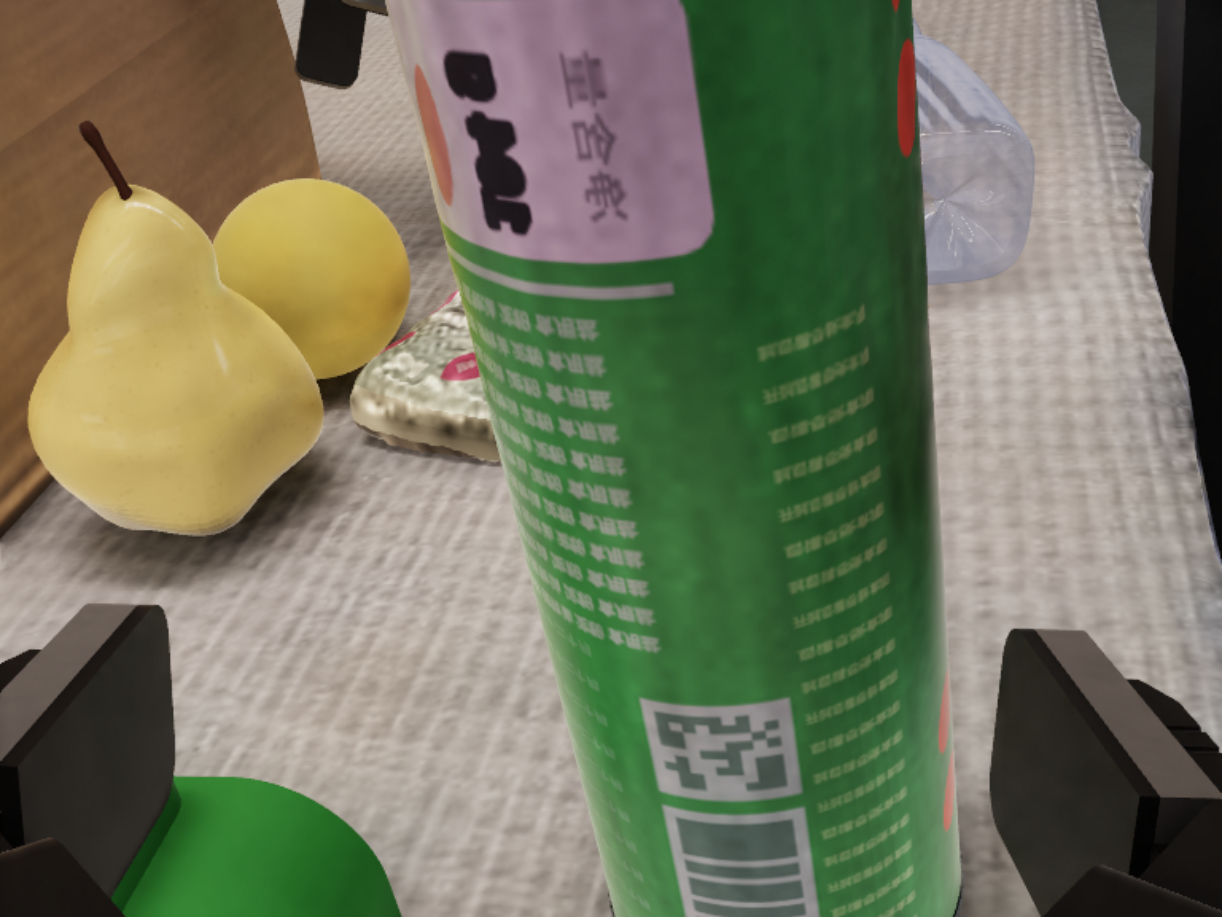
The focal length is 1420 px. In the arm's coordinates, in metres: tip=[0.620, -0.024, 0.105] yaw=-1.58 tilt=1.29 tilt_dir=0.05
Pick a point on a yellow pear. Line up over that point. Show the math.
Yellow pear: pixel (121, 389)
Where the gripper would land: below the image
Offset right in the image: about -0.137 m
Offset up in the image: about 0.204 m
Image right, in the arm's axes = (cos(yaw), sin(yaw)) = (cos(-1.58), sin(-1.58)) = (-0.009, -1.000)
Image up, in the arm's axes = (-sin(yaw), cos(yaw)) = (1.000, -0.009)
Move = offset right * image right + offset up * image up = -0.137 * (-0.009, -1.000) + 0.204 * (1.000, -0.009) = (0.205, 0.135) m
Goal = tip + move = (0.620, -0.024) + (0.205, 0.135) = (0.825, 0.111) m
Distance to move = sqrt(0.205^2 + 0.135^2) = 0.245 m
Lined up to begin with (within 0.02 m)? 0.245 >= 0.02, so no
